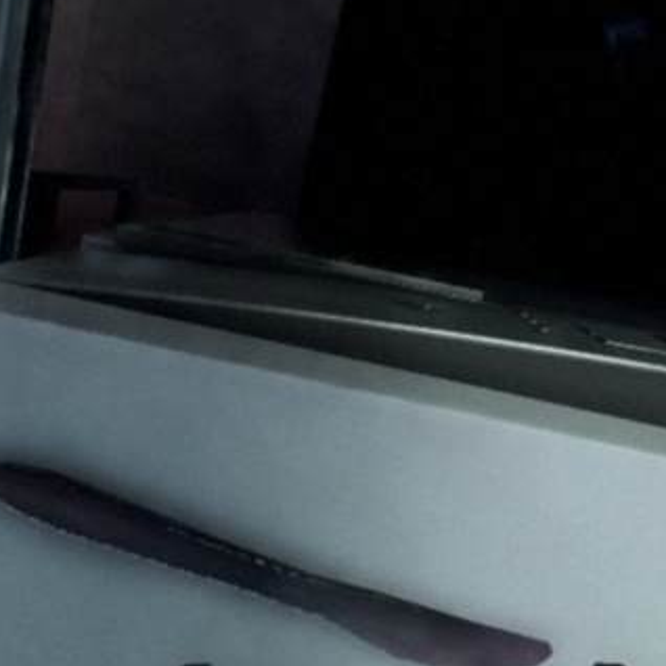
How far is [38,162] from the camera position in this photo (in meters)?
1.077

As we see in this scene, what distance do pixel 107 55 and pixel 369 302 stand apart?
0.863m

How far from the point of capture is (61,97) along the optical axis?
1.064 meters

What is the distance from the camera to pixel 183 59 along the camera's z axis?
1052mm

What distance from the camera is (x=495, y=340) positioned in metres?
0.262

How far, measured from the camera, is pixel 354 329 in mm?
263

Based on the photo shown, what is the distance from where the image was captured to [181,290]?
27.6cm

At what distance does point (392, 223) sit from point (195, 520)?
2.846 feet

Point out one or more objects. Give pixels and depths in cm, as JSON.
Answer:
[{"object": "dark plastic knife", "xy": [432, 627], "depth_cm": 22.6}]

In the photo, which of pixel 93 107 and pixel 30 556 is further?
pixel 93 107

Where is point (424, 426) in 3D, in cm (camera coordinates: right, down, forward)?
(2.4, 2.4, 22.0)

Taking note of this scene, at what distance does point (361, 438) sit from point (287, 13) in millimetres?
916

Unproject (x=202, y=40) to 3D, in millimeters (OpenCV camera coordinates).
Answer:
(-155, -348, 1048)

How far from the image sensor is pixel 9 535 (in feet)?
0.749

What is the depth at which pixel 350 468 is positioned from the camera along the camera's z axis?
0.730 feet

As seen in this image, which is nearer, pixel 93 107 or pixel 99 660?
pixel 99 660

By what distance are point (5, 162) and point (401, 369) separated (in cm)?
19.1
